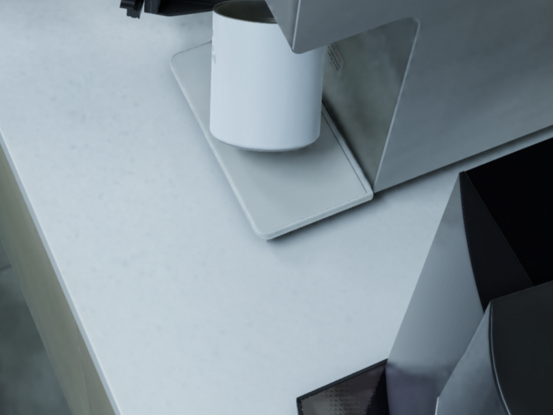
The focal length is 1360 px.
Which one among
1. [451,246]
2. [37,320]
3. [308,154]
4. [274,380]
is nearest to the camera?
[451,246]

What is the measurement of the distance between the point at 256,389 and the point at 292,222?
129mm

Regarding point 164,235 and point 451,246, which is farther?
point 164,235

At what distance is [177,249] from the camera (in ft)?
3.396

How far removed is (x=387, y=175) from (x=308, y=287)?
0.104m

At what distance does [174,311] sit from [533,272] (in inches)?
15.33

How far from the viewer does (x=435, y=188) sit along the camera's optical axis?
42.32 inches

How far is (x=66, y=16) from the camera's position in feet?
3.701

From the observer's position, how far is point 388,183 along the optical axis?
1.045 metres

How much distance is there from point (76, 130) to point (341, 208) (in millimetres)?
221

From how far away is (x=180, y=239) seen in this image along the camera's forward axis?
1.039m

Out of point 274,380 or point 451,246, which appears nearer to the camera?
point 451,246

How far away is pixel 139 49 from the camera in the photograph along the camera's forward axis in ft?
3.666

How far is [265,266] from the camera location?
103.4cm

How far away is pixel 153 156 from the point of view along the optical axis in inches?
42.19

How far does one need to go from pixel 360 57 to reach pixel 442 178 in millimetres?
154

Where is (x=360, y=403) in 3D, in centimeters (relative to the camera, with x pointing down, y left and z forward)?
(13.6, -5.8, 94.4)

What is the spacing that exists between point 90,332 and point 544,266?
0.420 meters

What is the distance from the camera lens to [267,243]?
3.421 feet

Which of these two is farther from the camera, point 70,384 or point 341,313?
point 70,384

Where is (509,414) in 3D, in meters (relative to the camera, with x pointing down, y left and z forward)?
(0.096, -0.108, 0.631)

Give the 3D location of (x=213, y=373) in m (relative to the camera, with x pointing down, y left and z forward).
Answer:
(0.121, 0.046, 0.990)

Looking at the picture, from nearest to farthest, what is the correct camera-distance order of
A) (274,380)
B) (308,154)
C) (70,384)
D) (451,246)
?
(451,246), (274,380), (308,154), (70,384)
